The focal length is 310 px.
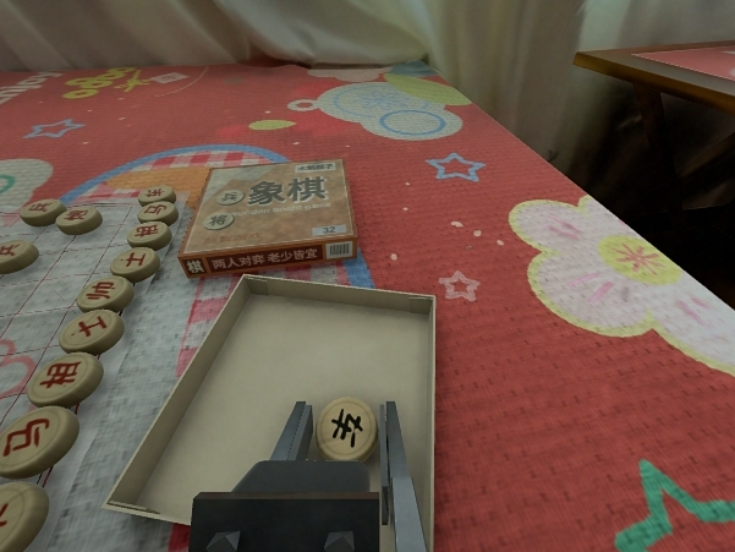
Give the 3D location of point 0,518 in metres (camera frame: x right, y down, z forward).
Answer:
(-0.136, 0.090, 0.120)

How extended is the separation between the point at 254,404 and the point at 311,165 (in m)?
0.22

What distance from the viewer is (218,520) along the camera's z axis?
46mm

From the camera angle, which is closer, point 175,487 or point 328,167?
point 175,487

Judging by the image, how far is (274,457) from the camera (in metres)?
0.11

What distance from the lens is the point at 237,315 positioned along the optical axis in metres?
0.20

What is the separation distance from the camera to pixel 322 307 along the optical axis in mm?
202

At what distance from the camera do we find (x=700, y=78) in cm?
54.3

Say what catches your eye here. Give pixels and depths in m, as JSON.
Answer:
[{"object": "cardboard box", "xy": [259, 201], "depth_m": 0.256}]

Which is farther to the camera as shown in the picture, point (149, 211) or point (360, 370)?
point (149, 211)

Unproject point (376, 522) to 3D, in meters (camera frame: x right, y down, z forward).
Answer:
(0.001, 0.035, 0.045)

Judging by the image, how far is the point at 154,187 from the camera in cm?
28.3

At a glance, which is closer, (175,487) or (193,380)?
(175,487)

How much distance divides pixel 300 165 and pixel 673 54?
0.91 m

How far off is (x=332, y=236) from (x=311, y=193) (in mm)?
61

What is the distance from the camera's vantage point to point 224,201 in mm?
256

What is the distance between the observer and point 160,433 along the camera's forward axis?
14.2cm
